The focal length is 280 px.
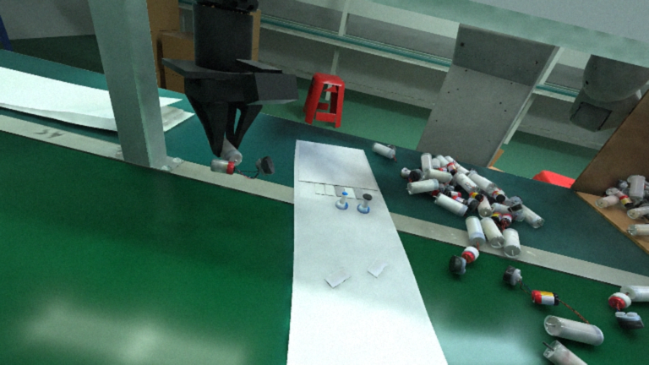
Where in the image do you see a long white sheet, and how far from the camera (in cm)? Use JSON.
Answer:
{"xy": [351, 326], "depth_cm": 27.4}

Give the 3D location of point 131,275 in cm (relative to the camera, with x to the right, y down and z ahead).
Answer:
(-19.0, 9.1, 27.5)

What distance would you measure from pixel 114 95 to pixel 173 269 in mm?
251

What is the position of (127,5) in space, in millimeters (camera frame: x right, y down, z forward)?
(-222, -199, 314)

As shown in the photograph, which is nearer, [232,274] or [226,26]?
[226,26]

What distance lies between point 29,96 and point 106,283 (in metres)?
0.49

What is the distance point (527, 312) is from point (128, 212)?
1.637 feet

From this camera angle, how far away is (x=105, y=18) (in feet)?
1.05

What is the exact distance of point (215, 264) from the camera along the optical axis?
0.996 feet

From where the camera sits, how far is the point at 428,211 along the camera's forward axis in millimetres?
474

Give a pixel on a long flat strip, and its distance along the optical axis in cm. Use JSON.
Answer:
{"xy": [34, 133], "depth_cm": 43.3}

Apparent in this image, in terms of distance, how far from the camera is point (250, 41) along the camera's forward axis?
285 millimetres

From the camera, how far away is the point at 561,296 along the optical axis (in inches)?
14.60

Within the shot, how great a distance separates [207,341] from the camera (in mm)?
238

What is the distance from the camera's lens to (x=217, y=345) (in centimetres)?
23.7

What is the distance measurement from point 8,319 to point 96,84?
608 millimetres

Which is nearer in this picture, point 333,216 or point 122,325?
point 122,325

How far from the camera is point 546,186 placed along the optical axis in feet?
2.21

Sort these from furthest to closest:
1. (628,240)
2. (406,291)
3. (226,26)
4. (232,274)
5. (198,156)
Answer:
(628,240)
(198,156)
(406,291)
(232,274)
(226,26)
